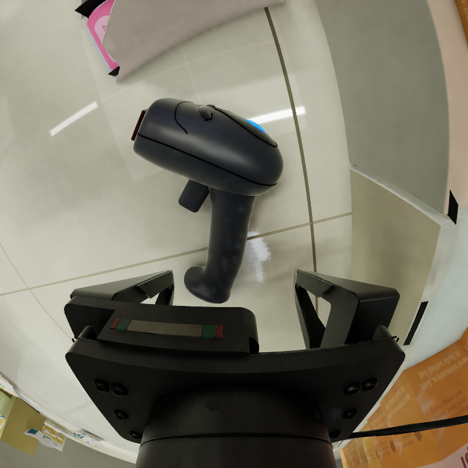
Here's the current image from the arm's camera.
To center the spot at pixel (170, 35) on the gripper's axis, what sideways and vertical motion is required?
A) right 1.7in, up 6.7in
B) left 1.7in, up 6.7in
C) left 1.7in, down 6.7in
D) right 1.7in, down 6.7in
B)
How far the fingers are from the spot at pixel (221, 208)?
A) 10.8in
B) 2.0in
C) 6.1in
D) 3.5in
B)
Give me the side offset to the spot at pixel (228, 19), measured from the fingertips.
left 0.2in
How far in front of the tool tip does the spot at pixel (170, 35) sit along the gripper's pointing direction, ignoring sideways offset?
0.7in
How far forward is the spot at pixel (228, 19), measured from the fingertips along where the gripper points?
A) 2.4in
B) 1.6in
B)
